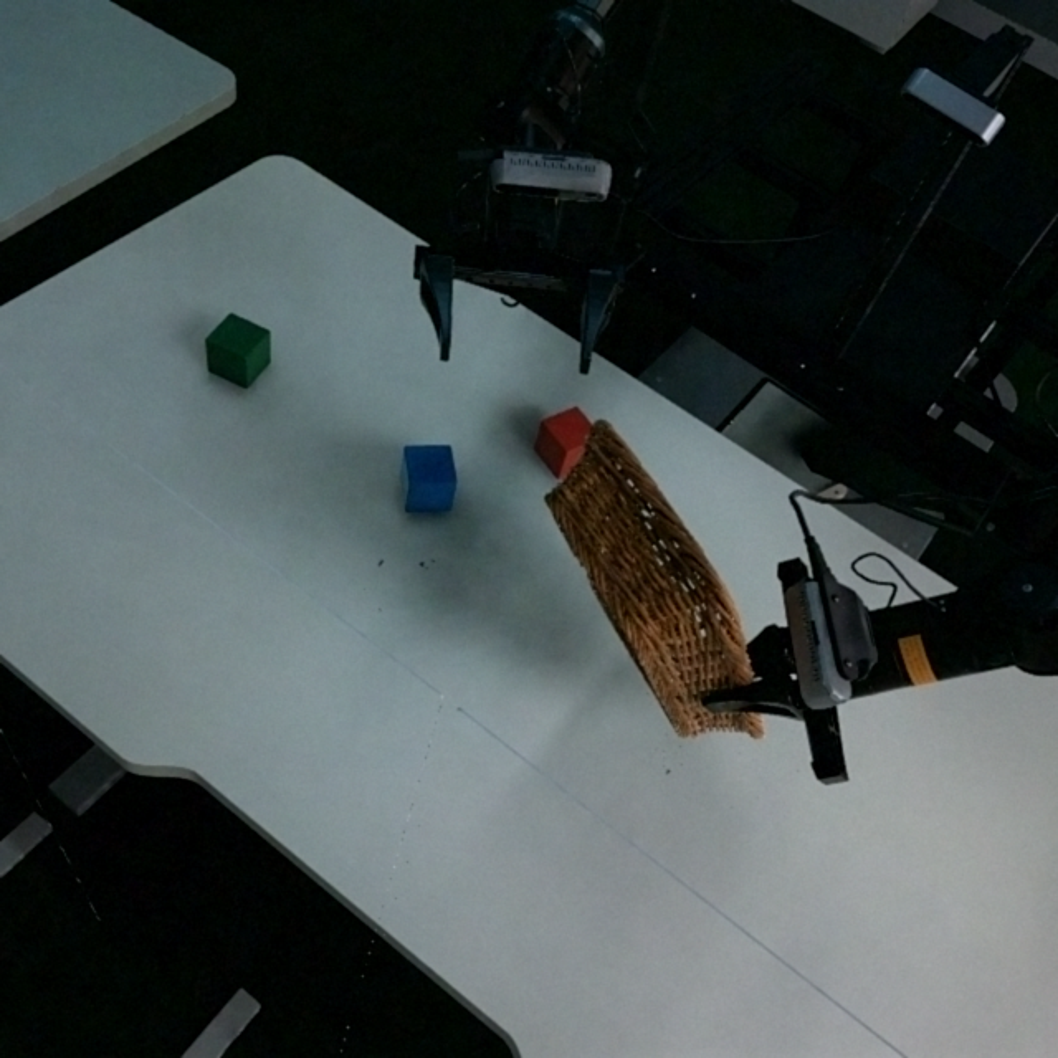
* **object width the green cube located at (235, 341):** 7.6 cm
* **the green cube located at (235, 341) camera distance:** 110.7 cm
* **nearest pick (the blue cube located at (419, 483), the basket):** The basket
